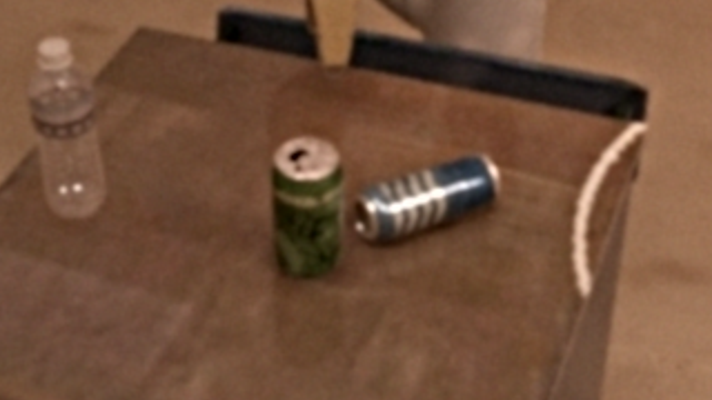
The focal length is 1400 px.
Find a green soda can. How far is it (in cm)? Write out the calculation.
Position in the image: (299, 205)
Endpoints: (307, 140), (307, 279)
Span in the image = 279 − 140 = 139 px
True span ≈ 13.1 cm
Depth = focal length × true span ÷ span in the image = 1400 × 13.1 ÷ 139 = 131.9 cm
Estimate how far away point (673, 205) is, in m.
2.58
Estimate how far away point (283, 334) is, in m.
1.26
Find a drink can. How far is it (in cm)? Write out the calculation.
Position in the image: (401, 205)
Endpoints: (356, 220), (495, 175)
Span in the image = √((495 − 356)² + (220 − 175)²) = 146 px
True span ≈ 13.9 cm
Depth = focal length × true span ÷ span in the image = 1400 × 13.9 ÷ 146 = 133.3 cm
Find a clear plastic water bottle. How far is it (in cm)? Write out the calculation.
Position in the image: (74, 181)
Endpoints: (38, 141), (95, 132)
Span in the image = √((95 − 38)² + (141 − 132)²) = 58 px
True span ≈ 5.5 cm
Depth = focal length × true span ÷ span in the image = 1400 × 5.5 ÷ 58 = 132.8 cm
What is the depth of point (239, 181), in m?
1.43
